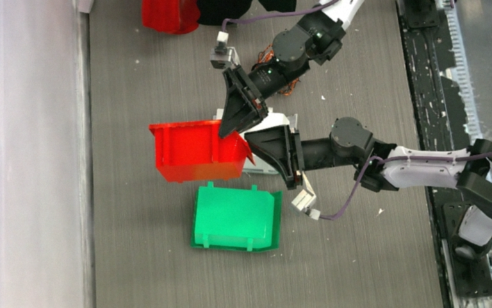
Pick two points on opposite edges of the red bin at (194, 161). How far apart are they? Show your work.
Physical size ≈ 17.1 cm
Edges: (155, 154), (249, 147)
Size in pixels = √((249 − 155)² + (154 − 147)²) = 94 px
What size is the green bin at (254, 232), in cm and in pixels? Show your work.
Physical size ≈ 18.6 cm
Edges: (193, 214), (280, 220)
Size in pixels = √((280 − 193)² + (220 − 214)²) = 87 px
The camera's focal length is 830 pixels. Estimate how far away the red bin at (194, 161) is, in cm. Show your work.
Depth = focal length × physical size ÷ size in pixels = 830 × 17.1 ÷ 94 = 151.0 cm
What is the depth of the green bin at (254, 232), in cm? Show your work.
Depth = focal length × physical size ÷ size in pixels = 830 × 18.6 ÷ 87 = 177.4 cm
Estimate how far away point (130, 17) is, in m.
1.892
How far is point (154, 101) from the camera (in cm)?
182.4
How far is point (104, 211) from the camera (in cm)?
174.2
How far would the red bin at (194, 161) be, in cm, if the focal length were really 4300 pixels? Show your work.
Depth = focal length × physical size ÷ size in pixels = 4300 × 17.1 ÷ 94 = 782.2 cm
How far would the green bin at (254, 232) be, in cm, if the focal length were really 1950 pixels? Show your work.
Depth = focal length × physical size ÷ size in pixels = 1950 × 18.6 ÷ 87 = 416.9 cm
